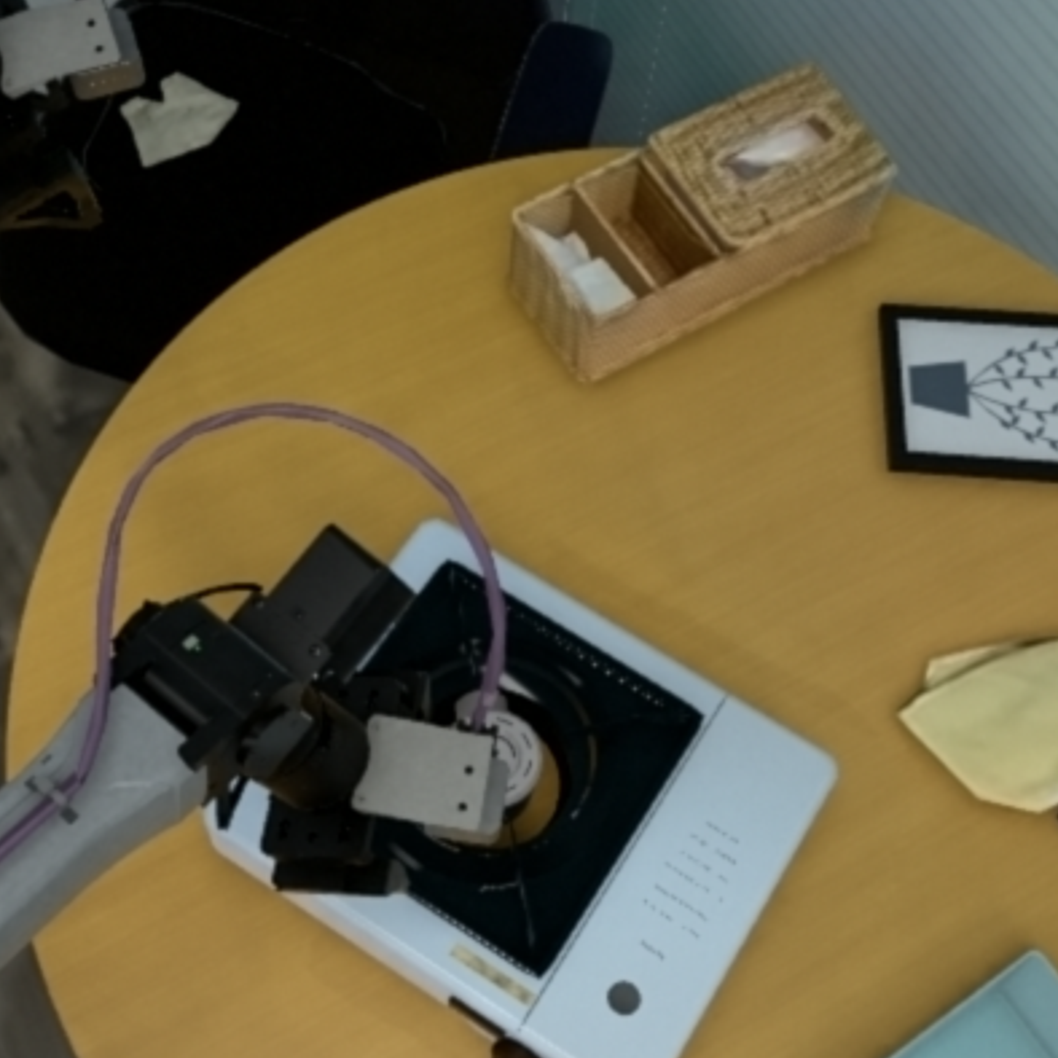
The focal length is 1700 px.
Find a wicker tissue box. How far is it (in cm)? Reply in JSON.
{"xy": [780, 232], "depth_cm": 134.8}
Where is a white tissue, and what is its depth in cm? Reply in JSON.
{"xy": [578, 267], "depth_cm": 133.7}
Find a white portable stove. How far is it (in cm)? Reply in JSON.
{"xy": [726, 809], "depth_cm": 113.0}
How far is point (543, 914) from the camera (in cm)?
108.9
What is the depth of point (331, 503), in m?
1.305
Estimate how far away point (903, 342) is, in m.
1.408
